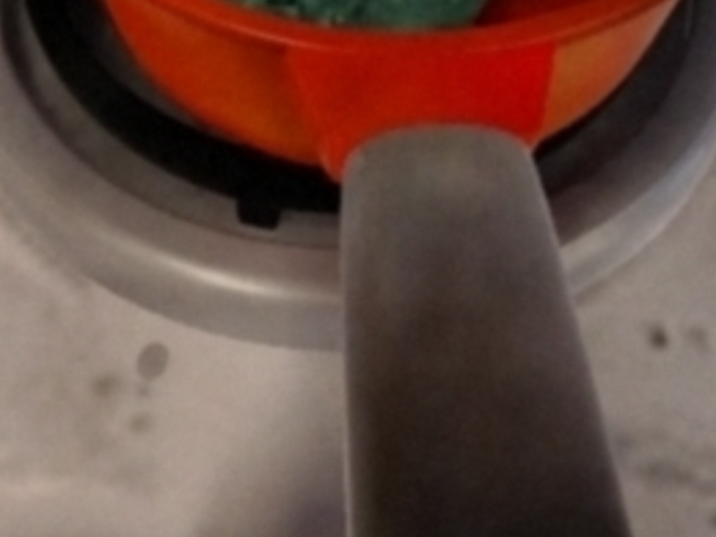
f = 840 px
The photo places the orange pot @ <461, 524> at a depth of 5.1cm.
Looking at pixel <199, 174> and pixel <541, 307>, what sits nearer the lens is pixel <541, 307>.
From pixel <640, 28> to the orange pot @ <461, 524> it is 7.0cm.
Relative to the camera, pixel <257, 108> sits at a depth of 10.0cm.
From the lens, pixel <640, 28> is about 9.9cm away.
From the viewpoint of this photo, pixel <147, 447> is 11.3cm away.
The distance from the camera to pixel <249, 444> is 11.3cm.
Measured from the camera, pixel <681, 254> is 12.9cm away.
